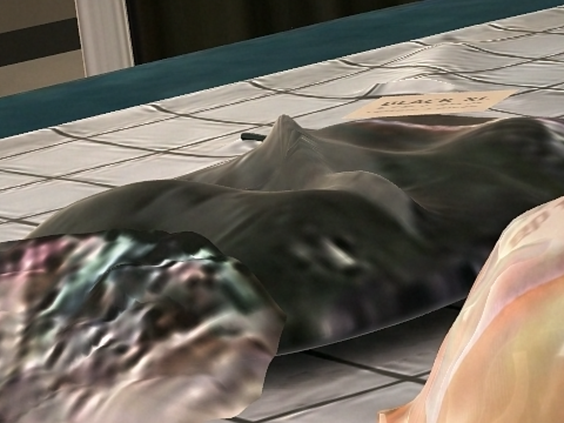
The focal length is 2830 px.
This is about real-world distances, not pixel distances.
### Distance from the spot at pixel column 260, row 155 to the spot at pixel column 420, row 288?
79 millimeters.

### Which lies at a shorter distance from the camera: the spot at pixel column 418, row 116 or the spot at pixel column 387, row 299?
The spot at pixel column 387, row 299.

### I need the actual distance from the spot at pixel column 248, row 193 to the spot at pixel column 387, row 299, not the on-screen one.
47 millimeters.

